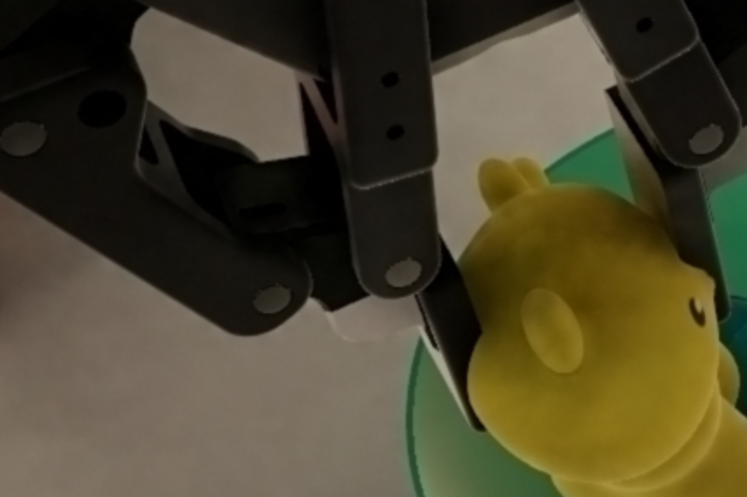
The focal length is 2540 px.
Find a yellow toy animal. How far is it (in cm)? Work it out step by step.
Position in the image: (581, 277)
Edge pixels: (470, 401), (715, 318)
Size in pixels = sqrt((715 - 470)^2 + (401 - 318)^2) = 259 px
Physical size ≈ 3.8 cm
Depth = focal length * physical size / size in pixels = 2540 * 3.8 / 259 = 37.3 cm
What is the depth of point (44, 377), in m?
0.597
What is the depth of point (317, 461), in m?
0.571
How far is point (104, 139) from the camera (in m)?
0.310
